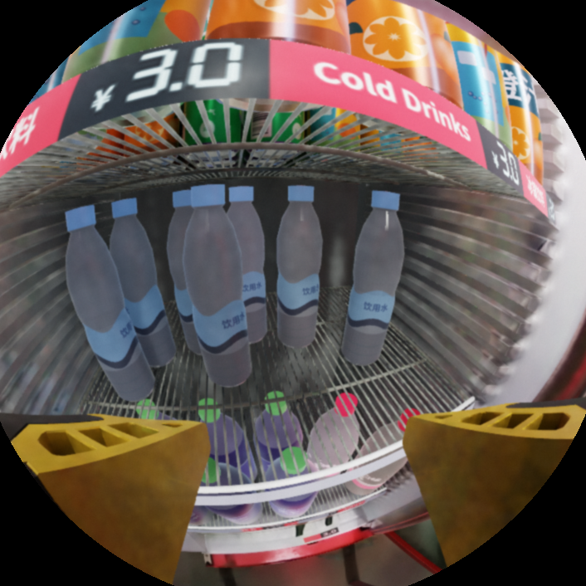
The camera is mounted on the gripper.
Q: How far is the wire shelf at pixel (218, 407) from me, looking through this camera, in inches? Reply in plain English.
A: The wire shelf at pixel (218, 407) sits about 8.4 inches away.
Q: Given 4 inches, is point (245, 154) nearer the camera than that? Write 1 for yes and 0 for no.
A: 0
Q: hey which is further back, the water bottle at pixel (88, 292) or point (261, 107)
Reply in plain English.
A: The farther one is the water bottle at pixel (88, 292).
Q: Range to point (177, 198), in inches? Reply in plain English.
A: It's roughly 7.9 inches from the lens.
